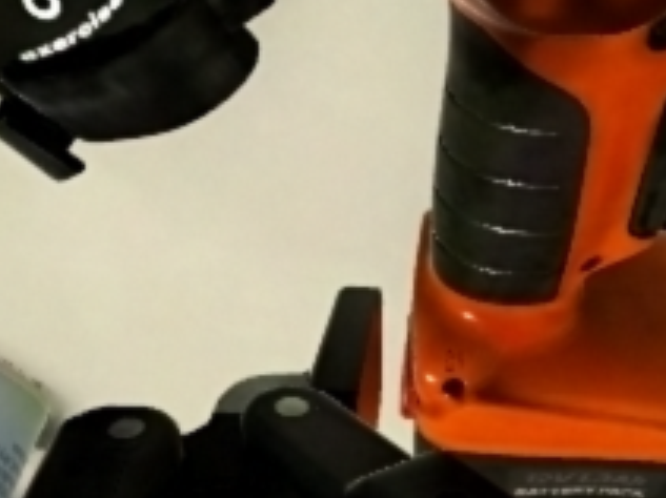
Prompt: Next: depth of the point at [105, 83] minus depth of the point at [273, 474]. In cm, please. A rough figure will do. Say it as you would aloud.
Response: Eleven centimetres

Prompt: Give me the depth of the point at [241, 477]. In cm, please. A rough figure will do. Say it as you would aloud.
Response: Eleven centimetres

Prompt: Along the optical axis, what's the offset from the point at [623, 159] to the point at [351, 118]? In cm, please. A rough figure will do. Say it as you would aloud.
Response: Nine centimetres

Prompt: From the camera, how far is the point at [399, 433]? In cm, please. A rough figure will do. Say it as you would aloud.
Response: Forty-seven centimetres

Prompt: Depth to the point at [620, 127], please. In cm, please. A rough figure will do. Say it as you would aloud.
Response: Twenty centimetres

